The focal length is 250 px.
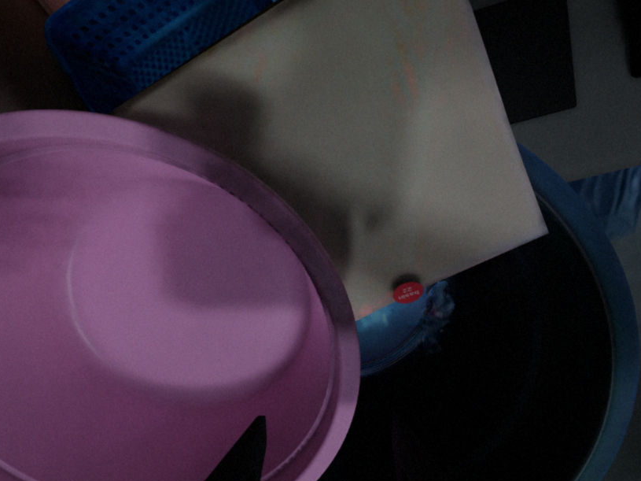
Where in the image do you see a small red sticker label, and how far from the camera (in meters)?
(404,294), 0.203 meters

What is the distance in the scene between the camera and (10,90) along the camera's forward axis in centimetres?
34.7

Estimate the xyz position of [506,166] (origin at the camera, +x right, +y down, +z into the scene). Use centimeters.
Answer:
(13.6, -5.5, 17.2)

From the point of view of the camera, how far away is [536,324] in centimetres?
27.4

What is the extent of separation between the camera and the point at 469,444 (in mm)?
337

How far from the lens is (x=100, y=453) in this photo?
0.197 m

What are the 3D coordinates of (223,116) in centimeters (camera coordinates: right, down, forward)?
(-6.5, -8.6, 16.8)

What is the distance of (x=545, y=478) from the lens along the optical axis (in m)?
0.267

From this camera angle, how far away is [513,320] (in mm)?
302

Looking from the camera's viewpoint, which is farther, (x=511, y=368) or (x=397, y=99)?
(x=511, y=368)

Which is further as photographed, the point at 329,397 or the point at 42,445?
the point at 42,445

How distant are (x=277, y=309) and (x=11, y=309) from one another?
170 mm

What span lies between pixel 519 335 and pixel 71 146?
422 millimetres

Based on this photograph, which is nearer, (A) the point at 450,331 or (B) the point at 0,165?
(B) the point at 0,165

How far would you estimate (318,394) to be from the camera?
162mm

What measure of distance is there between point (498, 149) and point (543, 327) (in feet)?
0.718

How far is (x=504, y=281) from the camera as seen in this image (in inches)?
11.59

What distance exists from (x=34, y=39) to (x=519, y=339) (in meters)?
0.855
